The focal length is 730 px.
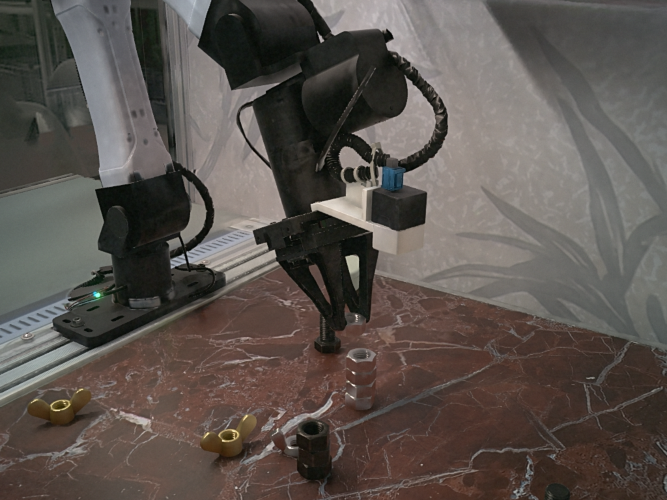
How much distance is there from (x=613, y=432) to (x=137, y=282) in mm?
494

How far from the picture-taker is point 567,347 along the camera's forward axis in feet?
2.453

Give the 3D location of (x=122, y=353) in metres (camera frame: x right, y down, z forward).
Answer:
(-0.211, 0.104, 0.734)

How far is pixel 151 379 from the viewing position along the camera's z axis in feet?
2.261

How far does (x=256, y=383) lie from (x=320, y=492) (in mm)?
163

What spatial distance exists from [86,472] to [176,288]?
31.4 centimetres

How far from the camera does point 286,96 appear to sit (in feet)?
1.944

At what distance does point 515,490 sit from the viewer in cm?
54.4

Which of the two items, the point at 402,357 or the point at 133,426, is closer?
the point at 133,426

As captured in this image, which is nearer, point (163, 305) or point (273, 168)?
point (273, 168)

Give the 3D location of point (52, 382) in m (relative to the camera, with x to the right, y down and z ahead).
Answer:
(-0.261, 0.123, 0.683)

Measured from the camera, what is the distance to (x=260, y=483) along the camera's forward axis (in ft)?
1.806

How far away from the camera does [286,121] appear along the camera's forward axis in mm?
594

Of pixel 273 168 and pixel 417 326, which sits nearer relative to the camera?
pixel 273 168

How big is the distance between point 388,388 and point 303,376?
81 mm

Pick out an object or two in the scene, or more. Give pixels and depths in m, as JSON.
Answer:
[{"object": "dark nut", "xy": [314, 435], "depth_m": 0.539}, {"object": "silver nut", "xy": [354, 321], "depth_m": 0.633}, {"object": "brass wing nut", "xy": [83, 396], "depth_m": 0.627}]

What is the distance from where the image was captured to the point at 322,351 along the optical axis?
733mm

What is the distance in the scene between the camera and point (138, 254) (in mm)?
788
